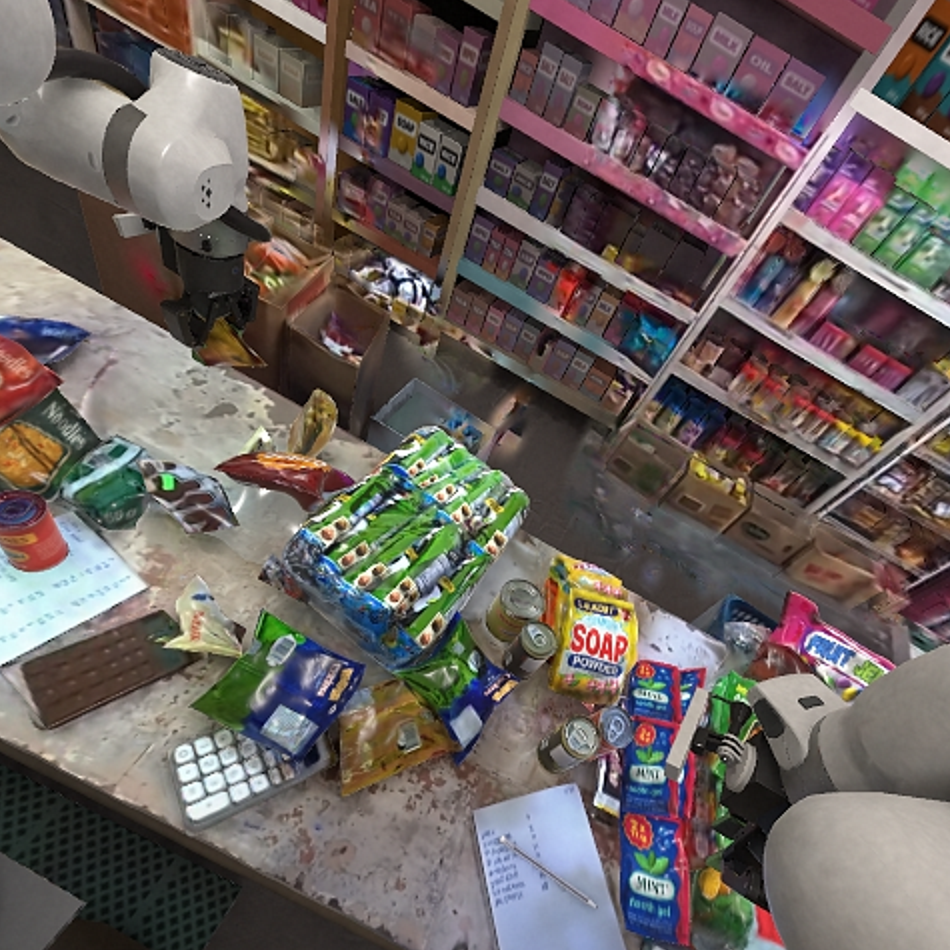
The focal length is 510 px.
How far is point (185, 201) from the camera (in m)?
0.501
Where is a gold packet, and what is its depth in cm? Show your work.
Location: (381, 719)
Endpoints: (338, 748), (435, 710)
Size in pixels = sqrt((435 - 338)^2 + (748 - 710)^2) = 104 px
Physical size ≈ 11.8 cm
Distance from the camera = focal length * physical size / size in pixels = 510 * 11.8 / 104 = 57.9 cm
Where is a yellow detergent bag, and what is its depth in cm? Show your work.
Location: (591, 653)
Endpoints: (588, 703), (608, 598)
Size in pixels = sqrt((608 - 588)^2 + (703 - 598)^2) = 107 px
Physical size ≈ 15.6 cm
Distance from the camera = focal length * physical size / size in pixels = 510 * 15.6 / 107 = 74.4 cm
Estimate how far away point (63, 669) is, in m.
0.544
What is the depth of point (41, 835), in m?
1.142
